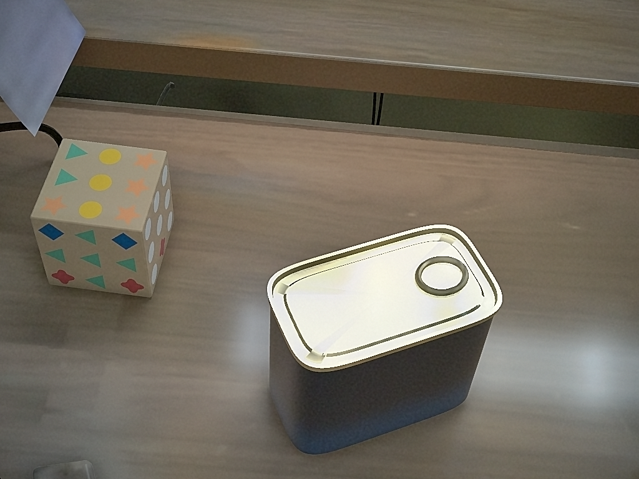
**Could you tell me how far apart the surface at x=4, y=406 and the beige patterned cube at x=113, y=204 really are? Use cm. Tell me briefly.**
Roughly 11.2 centimetres.

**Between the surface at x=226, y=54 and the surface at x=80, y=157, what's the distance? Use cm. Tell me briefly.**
The distance is about 13.1 centimetres.

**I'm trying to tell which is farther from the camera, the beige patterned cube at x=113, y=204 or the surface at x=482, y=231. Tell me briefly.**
The surface at x=482, y=231, by depth.

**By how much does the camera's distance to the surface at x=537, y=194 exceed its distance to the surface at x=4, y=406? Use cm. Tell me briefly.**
Around 10.6 centimetres deeper.

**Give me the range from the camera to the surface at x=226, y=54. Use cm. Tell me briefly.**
About 58.8 centimetres from the camera.

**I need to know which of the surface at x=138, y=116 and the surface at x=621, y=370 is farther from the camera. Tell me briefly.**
The surface at x=138, y=116, it's more distant.

